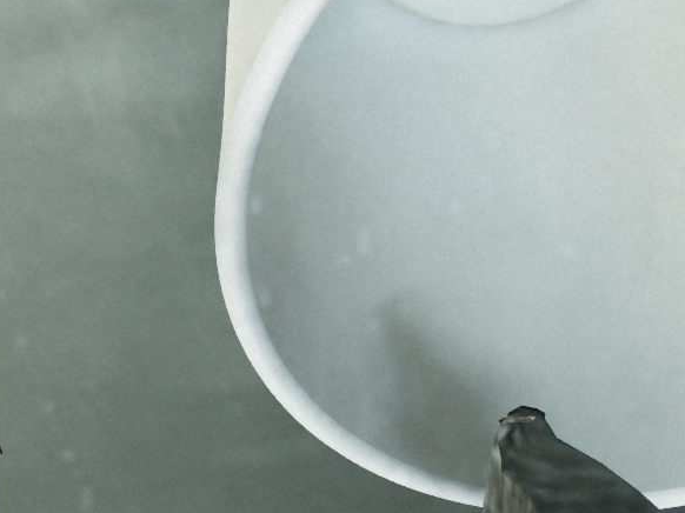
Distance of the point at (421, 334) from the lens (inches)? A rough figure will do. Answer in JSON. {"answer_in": 8}
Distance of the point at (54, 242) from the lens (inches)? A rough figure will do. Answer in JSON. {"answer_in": 11}
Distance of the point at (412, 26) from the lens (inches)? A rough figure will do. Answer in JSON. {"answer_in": 10}
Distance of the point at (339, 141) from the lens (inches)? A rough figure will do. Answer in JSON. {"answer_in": 9}
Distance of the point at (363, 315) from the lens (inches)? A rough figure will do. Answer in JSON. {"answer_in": 8}
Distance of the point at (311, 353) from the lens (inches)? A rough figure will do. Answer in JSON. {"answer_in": 7}
